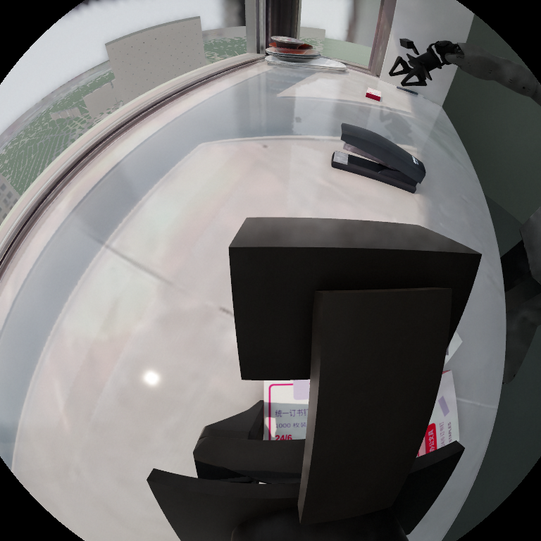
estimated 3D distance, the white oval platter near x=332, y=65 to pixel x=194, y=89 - 0.503 m
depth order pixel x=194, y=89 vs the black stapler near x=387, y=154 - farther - pixel x=194, y=89
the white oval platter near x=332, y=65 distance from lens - 0.546 m
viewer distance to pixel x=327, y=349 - 0.025 m
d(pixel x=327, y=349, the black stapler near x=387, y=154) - 0.273 m
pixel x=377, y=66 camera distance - 0.541 m
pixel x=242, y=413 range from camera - 0.099 m
